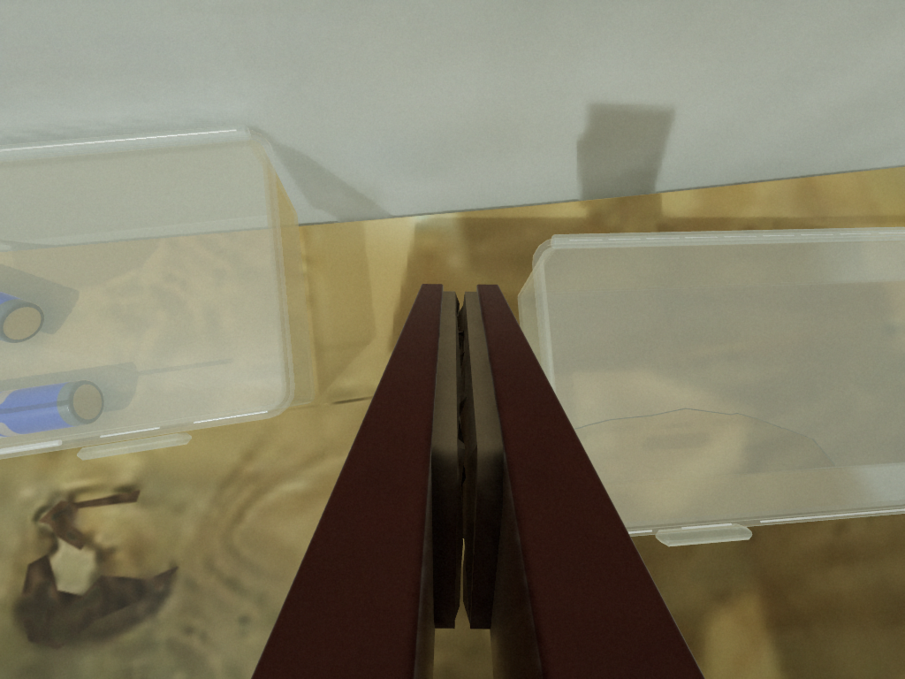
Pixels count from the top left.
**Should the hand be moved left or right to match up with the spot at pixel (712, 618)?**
right

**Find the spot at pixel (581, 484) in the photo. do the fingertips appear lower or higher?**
Higher.

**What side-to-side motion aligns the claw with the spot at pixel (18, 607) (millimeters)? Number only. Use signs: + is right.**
-135

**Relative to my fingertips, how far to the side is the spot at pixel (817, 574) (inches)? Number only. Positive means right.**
5.0

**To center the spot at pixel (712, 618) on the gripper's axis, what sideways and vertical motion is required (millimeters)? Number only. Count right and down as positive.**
[86, 111]

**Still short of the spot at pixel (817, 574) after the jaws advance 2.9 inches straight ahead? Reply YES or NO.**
NO.

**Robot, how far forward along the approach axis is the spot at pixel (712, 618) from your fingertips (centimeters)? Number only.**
2.1

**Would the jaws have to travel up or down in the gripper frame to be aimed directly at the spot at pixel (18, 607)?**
down

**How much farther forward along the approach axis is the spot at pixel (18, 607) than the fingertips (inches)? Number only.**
0.6

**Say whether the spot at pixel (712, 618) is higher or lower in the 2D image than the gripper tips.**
Lower.

